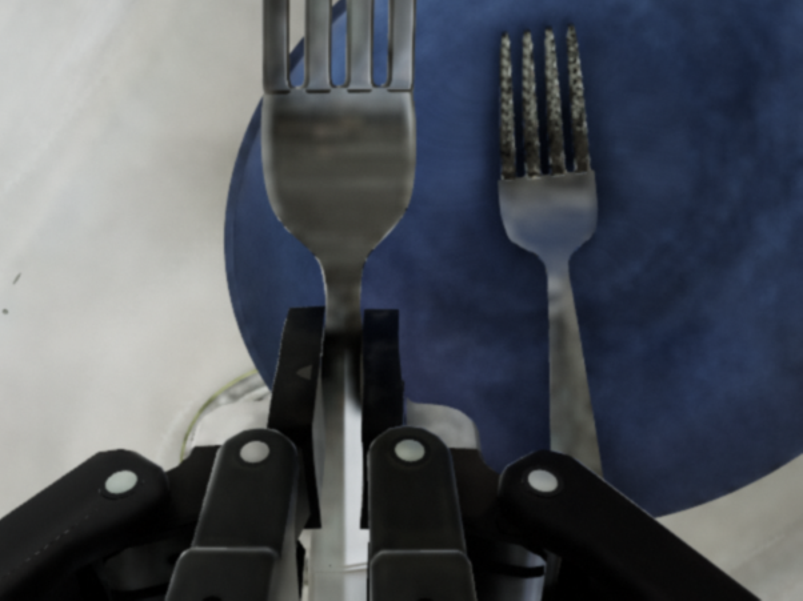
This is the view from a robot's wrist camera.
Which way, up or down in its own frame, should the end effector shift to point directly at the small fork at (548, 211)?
down
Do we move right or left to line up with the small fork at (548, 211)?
right
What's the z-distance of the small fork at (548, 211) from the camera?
245 mm
